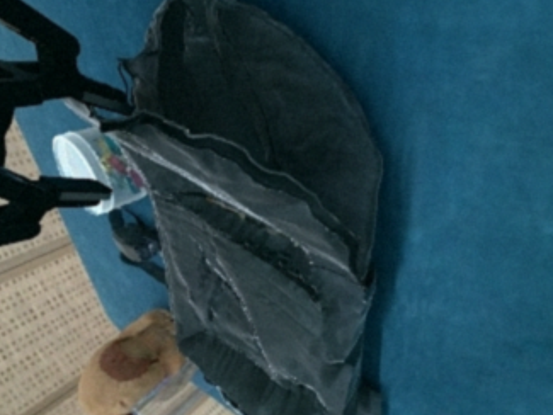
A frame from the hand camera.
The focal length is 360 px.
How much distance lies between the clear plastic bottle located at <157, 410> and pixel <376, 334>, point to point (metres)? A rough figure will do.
0.32 m.
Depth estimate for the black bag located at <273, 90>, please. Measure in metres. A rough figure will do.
0.26 m.
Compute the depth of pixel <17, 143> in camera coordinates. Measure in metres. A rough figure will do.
1.09 m.
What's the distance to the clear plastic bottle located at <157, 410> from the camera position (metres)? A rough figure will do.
0.47 m.
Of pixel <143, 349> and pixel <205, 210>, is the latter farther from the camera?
No.
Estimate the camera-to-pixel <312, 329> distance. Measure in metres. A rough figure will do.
0.29 m.
